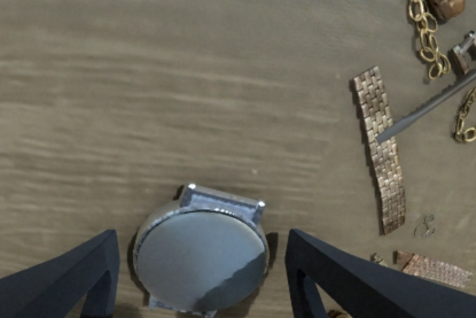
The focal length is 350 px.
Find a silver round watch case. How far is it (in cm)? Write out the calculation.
Pixel: (224, 269)
Edge pixels: (136, 262), (266, 262)
Size in pixels = 266 − 136 = 130 px
True size ≈ 4.4 cm
Distance from the camera = focal length × true size ÷ size in pixels = 350 × 4.4 ÷ 130 = 11.8 cm
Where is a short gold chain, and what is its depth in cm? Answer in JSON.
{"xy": [420, 15], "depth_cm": 9.2}
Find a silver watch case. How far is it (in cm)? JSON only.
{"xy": [213, 202], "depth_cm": 11.2}
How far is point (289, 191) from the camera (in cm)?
11.8
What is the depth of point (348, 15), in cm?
9.5
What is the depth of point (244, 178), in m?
0.116
